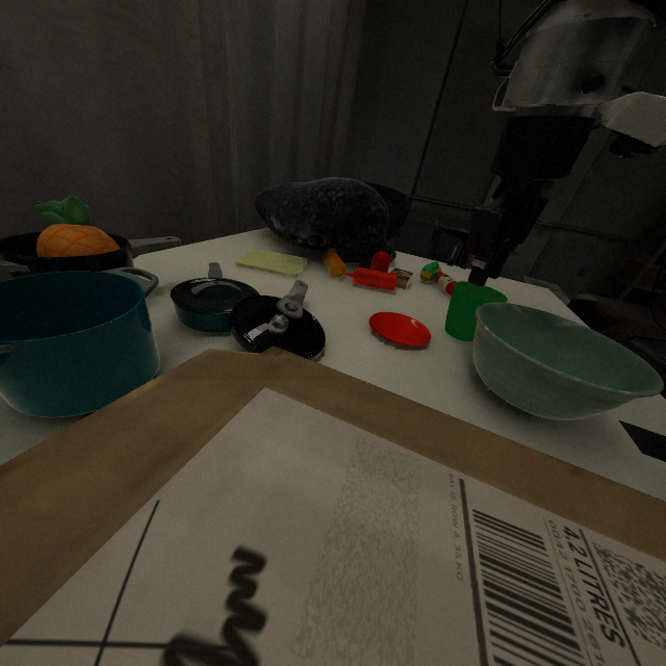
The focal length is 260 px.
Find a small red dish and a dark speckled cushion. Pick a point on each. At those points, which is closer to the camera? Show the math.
Small red dish: at (401, 330), depth ~ 41.6 cm
Dark speckled cushion: at (308, 214), depth ~ 55.5 cm
Comparison: 41.6 < 55.5
Answer: small red dish
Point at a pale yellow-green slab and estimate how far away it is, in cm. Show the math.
Position in the image: (262, 263)
Edges: (242, 256), (303, 268)
Apparent size = sqrt((303 - 242)**2 + (268 - 256)**2) = 62 px
Actual size ~ 14.0 cm
Distance = focal length * actual size / apparent size = 260 * 14.0 / 62 = 58.7 cm
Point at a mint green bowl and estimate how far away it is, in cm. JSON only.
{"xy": [603, 377], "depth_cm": 29.0}
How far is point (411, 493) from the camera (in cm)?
8.6
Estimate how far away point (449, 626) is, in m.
0.060
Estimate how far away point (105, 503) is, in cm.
6.7
